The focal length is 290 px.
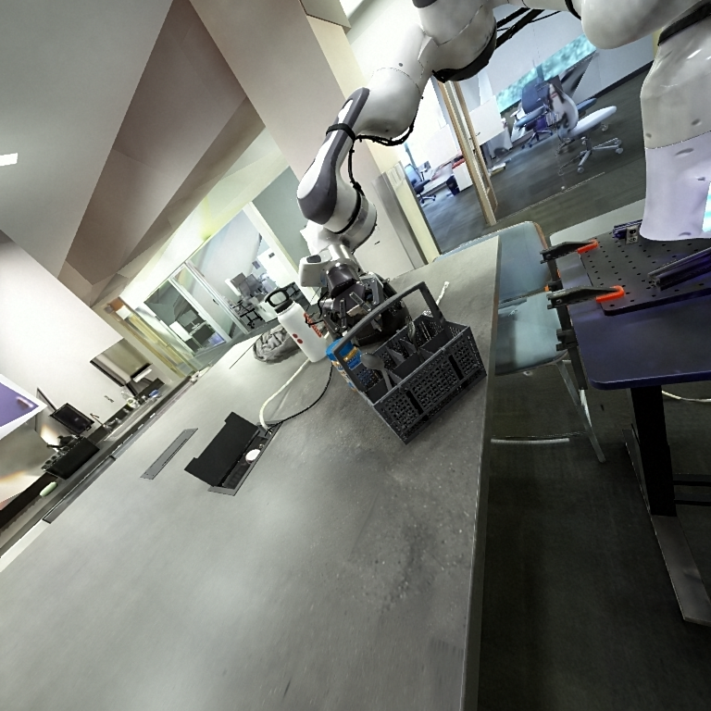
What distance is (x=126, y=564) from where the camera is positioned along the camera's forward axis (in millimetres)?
710

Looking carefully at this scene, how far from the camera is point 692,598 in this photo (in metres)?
0.753

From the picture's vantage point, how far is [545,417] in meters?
1.449

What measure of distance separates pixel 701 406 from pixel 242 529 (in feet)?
5.572

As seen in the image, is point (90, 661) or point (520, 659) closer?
point (90, 661)

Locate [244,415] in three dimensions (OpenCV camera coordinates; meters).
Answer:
(-0.394, 0.212, 1.022)

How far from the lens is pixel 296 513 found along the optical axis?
537 millimetres

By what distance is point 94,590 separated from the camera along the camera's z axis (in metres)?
0.698

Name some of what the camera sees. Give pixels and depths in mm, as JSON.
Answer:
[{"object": "white water bottle", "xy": [309, 343], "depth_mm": 992}, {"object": "grey cutlery basket", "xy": [427, 403], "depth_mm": 507}]

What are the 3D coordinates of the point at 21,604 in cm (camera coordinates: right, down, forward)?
(-97.6, 72.9, 84.0)

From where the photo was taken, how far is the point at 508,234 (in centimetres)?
120.4

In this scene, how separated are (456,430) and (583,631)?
3.152 ft

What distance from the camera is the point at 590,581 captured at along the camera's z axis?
0.941 meters

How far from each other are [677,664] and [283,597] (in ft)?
3.586

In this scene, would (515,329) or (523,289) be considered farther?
(523,289)

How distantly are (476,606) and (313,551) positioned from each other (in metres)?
0.247

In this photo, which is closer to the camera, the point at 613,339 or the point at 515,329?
the point at 613,339

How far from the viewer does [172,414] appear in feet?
5.149
